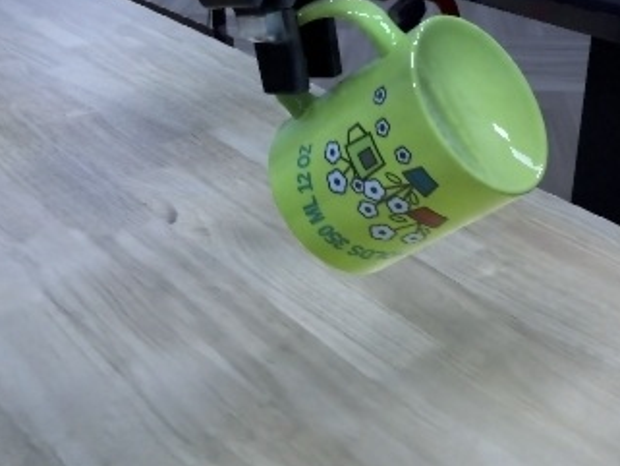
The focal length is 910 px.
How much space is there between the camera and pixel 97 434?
449 millimetres

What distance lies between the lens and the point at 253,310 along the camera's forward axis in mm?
538

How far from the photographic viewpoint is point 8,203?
66.1 centimetres

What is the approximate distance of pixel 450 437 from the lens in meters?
0.439

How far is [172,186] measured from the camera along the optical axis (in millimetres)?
681

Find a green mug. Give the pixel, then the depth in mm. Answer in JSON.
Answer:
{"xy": [360, 207], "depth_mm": 385}

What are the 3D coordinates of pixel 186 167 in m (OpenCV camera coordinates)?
(-0.095, -0.051, 0.709)

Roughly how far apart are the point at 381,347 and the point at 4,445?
7.79 inches

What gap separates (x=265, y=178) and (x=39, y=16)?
1.695ft

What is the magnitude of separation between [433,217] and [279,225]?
259mm

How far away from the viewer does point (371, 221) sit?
1.272 feet

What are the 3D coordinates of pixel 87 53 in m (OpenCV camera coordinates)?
(-0.229, -0.186, 0.952)

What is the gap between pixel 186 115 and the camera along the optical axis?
80.2 cm

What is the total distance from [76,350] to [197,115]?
1.113 feet

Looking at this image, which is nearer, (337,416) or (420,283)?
(337,416)

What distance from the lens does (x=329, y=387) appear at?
47.4cm

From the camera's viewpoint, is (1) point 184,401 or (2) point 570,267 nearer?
(1) point 184,401

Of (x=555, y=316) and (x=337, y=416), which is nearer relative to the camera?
(x=337, y=416)
